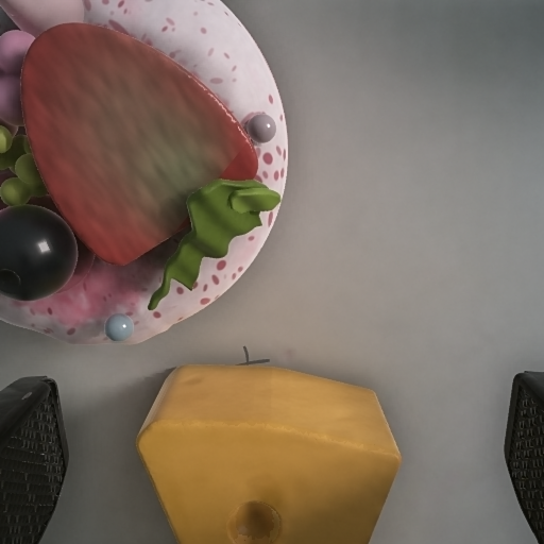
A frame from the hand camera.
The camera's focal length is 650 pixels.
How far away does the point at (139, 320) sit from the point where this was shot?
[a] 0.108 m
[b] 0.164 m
[a] 0.108 m
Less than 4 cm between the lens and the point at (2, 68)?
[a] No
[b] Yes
[a] No
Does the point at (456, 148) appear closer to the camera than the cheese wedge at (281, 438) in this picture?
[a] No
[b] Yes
[a] No
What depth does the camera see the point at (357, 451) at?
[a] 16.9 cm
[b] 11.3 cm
[b] 11.3 cm
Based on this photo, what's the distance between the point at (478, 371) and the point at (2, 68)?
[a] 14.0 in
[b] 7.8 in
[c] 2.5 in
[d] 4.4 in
[d] 4.4 in
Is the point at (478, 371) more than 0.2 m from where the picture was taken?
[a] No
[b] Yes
[a] No
